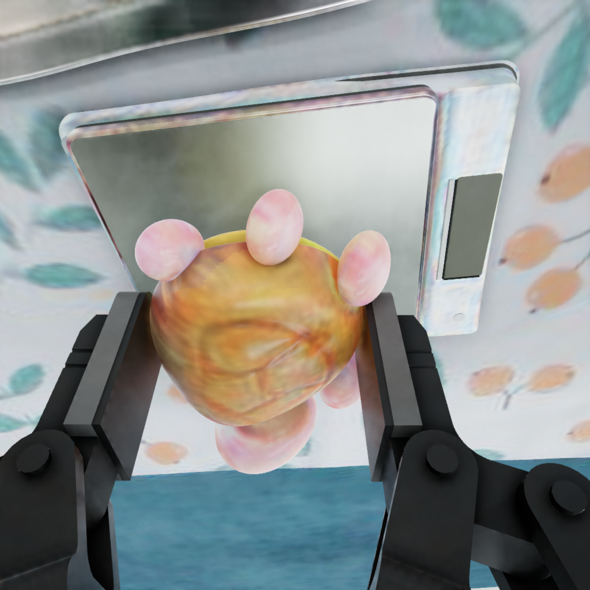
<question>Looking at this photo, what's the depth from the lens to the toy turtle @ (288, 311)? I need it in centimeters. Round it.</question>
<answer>about 9 centimetres</answer>
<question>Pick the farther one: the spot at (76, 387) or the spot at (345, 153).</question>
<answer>the spot at (345, 153)</answer>
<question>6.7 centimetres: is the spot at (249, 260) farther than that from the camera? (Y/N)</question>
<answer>Y</answer>
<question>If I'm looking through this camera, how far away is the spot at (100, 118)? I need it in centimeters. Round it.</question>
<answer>about 13 centimetres</answer>
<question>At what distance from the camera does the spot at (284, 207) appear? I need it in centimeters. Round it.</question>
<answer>about 9 centimetres</answer>
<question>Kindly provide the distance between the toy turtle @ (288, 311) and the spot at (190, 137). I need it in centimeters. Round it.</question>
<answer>about 6 centimetres</answer>
